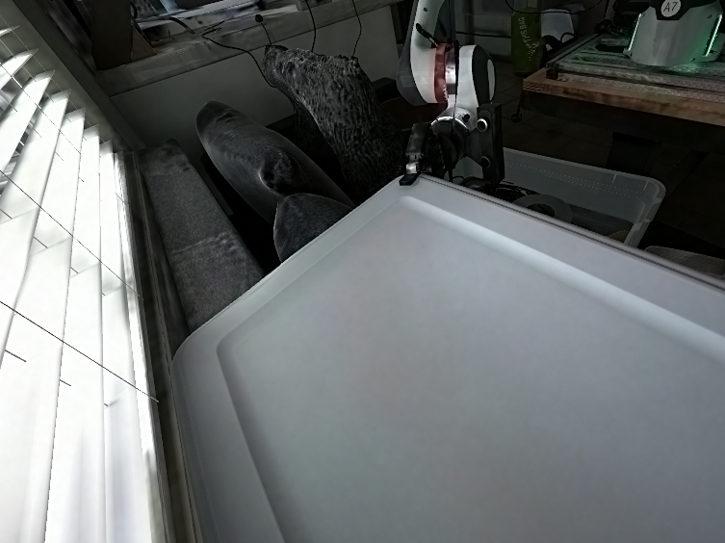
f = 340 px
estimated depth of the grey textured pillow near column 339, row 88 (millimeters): 674
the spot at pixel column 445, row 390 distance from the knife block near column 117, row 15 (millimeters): 1378
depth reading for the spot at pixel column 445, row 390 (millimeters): 296
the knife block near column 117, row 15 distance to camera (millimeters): 1029
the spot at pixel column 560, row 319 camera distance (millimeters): 283
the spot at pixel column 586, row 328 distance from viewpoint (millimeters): 268
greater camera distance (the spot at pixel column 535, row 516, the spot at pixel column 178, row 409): spot at pixel column 178, row 409
